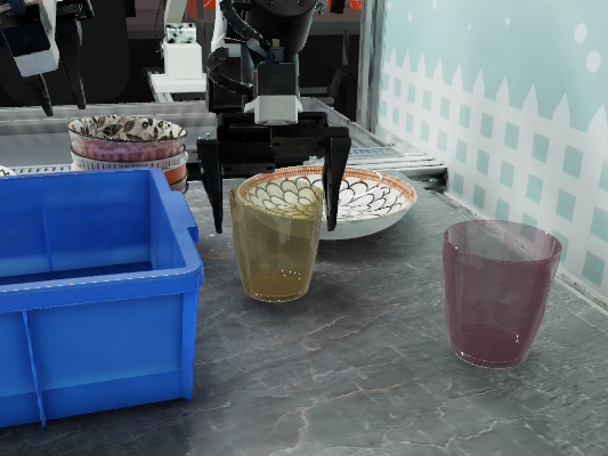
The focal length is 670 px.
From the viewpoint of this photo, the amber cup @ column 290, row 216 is 54.6 cm away.
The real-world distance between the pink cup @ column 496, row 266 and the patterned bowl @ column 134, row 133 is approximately 43.6 cm.
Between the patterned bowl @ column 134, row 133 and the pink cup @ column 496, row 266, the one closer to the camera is the pink cup.
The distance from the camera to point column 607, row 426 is 43.4 cm.
